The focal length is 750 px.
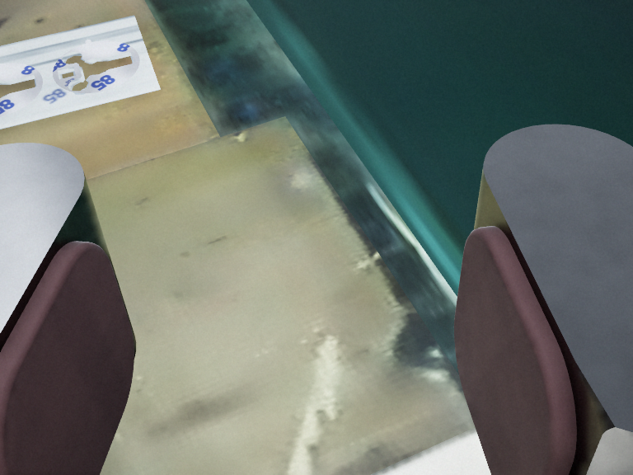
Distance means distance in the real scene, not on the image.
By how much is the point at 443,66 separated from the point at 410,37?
0.029 meters

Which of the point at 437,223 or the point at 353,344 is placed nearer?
the point at 353,344

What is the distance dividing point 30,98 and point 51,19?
0.238 feet

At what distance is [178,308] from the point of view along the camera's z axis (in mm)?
269

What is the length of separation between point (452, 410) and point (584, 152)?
15.9 cm

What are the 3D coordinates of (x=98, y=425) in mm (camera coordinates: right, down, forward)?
(-28, 24, 97)

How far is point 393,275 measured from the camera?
10.91 inches

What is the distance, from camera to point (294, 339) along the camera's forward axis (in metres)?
0.259

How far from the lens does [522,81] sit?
365 mm

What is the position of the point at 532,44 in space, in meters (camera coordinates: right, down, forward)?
(0.110, -0.098, 0.383)

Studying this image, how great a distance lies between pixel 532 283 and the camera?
8.0cm

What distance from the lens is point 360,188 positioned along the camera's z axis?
30.7 cm

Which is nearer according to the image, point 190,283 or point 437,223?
point 190,283

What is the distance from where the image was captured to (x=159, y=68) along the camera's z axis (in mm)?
364

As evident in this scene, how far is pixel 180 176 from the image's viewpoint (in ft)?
1.029

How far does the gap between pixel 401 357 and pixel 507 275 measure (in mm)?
174

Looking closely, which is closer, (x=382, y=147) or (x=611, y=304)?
(x=611, y=304)
